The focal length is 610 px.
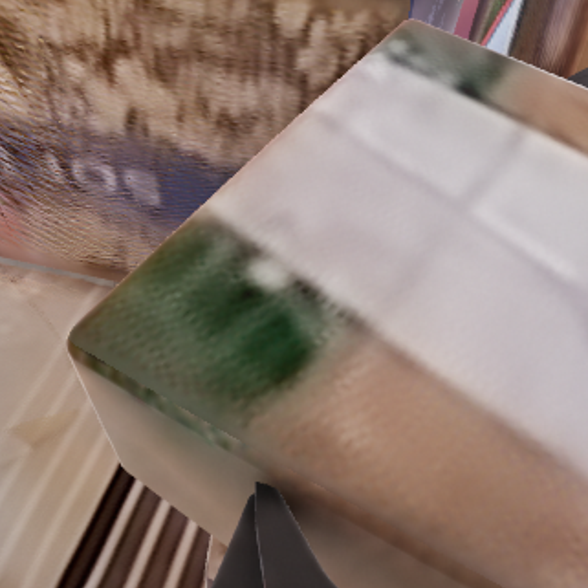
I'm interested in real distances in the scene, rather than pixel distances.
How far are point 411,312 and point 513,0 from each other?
1.148 feet

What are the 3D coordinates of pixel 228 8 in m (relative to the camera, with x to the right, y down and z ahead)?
(-0.026, -0.109, 0.240)

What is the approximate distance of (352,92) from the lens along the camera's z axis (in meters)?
0.161

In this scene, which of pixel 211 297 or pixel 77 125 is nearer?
pixel 211 297

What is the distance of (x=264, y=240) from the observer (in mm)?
127

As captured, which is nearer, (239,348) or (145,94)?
(239,348)

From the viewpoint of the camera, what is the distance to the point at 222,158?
30.2 centimetres

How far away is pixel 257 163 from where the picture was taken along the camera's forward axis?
14.1cm

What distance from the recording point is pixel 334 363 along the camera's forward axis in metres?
0.110

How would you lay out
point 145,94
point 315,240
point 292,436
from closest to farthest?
point 292,436 < point 315,240 < point 145,94

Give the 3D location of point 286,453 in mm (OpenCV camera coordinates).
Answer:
(-1, 26, 98)

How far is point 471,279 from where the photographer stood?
12.5cm

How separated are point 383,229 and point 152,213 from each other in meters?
0.241

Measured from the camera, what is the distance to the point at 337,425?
10.2 cm

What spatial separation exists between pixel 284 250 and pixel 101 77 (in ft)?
0.646

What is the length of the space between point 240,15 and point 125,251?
19.1 centimetres

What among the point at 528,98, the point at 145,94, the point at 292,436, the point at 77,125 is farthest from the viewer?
the point at 77,125

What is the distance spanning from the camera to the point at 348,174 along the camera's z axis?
0.142 m

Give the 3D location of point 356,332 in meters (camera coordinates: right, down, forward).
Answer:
(0.011, 0.007, 0.114)

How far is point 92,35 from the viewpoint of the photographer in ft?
0.858

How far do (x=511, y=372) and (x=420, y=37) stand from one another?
11.0 cm
